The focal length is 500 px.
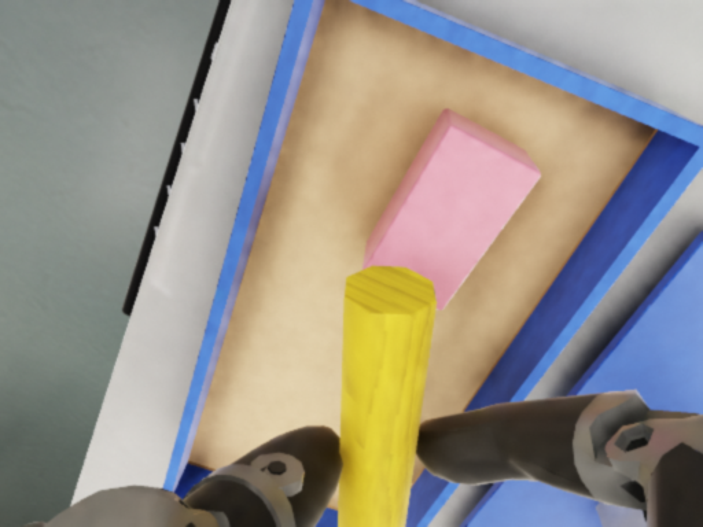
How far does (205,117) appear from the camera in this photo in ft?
0.393

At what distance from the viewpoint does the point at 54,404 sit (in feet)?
3.901

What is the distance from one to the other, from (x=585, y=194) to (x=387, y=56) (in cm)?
5.2

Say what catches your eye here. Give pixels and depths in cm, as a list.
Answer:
- eraser (457, 154): 9.2 cm
- pencil (393, 330): 6.8 cm

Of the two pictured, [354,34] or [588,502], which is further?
[588,502]

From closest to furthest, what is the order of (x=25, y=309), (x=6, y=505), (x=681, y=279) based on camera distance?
(x=681, y=279)
(x=25, y=309)
(x=6, y=505)

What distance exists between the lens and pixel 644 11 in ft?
0.330

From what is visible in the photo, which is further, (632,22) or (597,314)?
(597,314)

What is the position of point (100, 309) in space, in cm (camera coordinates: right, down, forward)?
(-51.7, 9.5, 103.3)

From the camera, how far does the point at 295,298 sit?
0.129 metres

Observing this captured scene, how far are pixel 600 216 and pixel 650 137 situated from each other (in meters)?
0.018

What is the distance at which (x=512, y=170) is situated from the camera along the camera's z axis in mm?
92

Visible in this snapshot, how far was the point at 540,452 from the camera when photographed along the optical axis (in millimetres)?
67

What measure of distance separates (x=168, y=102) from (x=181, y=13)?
0.137m

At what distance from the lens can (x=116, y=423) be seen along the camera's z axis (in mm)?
177

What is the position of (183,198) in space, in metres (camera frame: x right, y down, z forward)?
(-0.044, -0.017, 0.131)

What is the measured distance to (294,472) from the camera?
7.2cm

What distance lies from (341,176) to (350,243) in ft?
0.055
